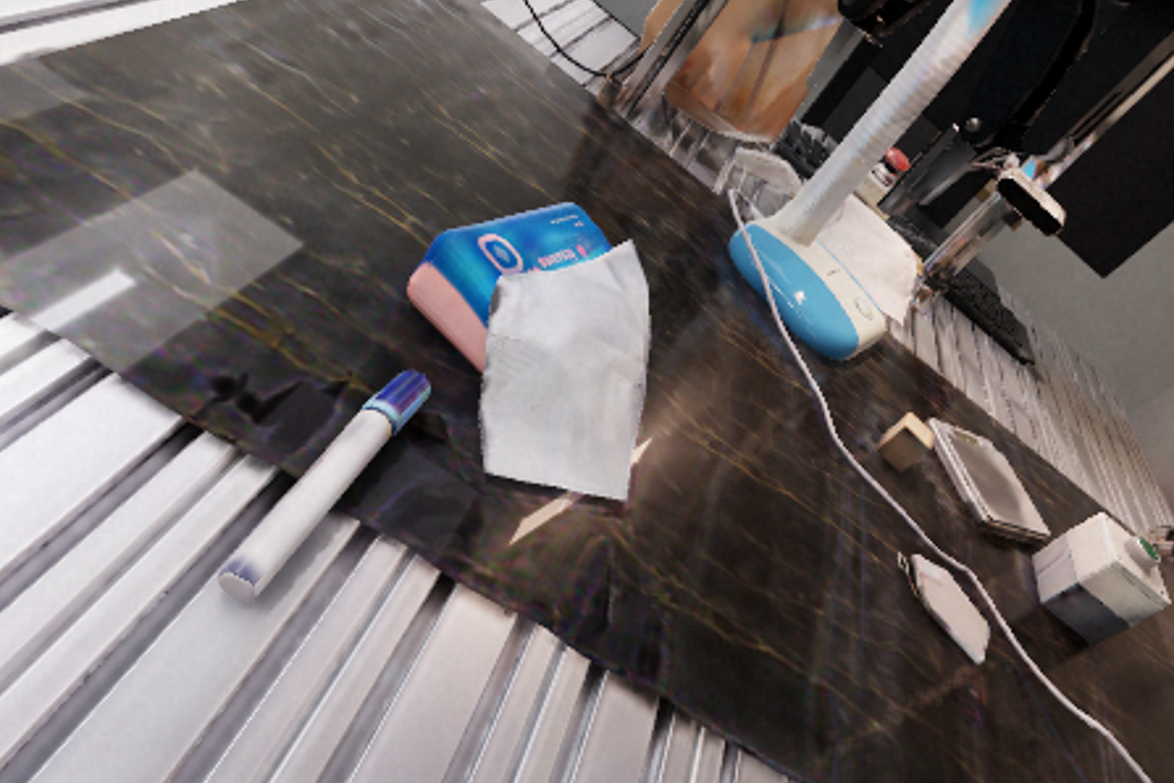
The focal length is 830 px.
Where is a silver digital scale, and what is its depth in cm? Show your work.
Location: (996, 511)
Endpoints: (951, 425), (1020, 541)
Size in the image = √((1020 - 951)² + (541 - 425)²) = 135 px
Physical size ≈ 12.9 cm
Depth = focal length · physical size / size in the image = 830 · 12.9 / 135 = 79.3 cm
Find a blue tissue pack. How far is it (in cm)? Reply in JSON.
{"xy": [539, 321], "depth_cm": 43.2}
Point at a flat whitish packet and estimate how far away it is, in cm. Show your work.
Location: (936, 587)
Endpoints: (911, 559), (984, 654)
Size in the image = √((984 - 911)² + (654 - 559)²) = 120 px
Physical size ≈ 8.5 cm
Depth = focal length · physical size / size in the image = 830 · 8.5 / 120 = 58.8 cm
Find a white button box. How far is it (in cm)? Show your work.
Location: (1112, 589)
Endpoints: (1048, 609), (1152, 548)
Size in the image = √((1152 - 1048)² + (609 - 548)²) = 121 px
Physical size ≈ 9.8 cm
Depth = focal length · physical size / size in the image = 830 · 9.8 / 121 = 67.2 cm
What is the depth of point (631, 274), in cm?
51.6
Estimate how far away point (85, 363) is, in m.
0.328
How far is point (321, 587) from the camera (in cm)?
34.4
